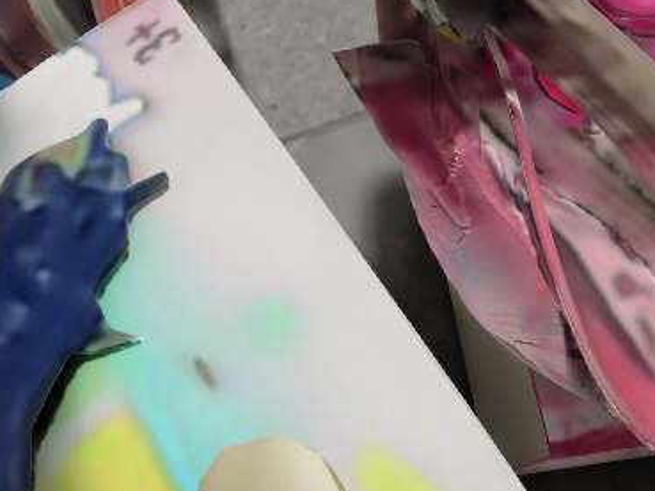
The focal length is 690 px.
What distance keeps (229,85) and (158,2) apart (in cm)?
4.3

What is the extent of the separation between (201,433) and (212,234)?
0.057 meters

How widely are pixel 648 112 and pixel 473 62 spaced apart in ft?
0.250

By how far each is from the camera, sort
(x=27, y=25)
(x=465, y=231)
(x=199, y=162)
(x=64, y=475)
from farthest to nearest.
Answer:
(x=27, y=25) > (x=465, y=231) > (x=199, y=162) > (x=64, y=475)

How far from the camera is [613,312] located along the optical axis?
208 millimetres

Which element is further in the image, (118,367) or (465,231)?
(465,231)

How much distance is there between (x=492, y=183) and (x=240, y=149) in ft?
0.287

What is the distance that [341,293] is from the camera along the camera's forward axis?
0.609 ft

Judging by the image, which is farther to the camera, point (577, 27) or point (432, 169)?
point (432, 169)

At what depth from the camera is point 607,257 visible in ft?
0.703

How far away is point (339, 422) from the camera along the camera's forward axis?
171 mm

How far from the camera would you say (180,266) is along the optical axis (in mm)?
195

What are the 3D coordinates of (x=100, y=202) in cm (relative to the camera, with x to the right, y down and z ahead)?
(-6.5, -1.2, 19.3)

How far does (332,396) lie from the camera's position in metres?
0.174

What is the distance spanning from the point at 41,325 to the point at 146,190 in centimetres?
5.0

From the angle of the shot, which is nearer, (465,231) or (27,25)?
(465,231)

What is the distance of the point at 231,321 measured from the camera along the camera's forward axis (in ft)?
0.614

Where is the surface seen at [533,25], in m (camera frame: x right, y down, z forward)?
(0.059, -0.064, 0.211)

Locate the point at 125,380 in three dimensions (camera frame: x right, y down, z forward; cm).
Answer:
(-5.7, 3.8, 18.6)

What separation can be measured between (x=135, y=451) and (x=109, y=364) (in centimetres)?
2.6

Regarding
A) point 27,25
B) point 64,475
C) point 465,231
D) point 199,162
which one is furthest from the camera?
point 27,25

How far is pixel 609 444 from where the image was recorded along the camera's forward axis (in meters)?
0.261

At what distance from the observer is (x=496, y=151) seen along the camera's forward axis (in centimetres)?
24.4
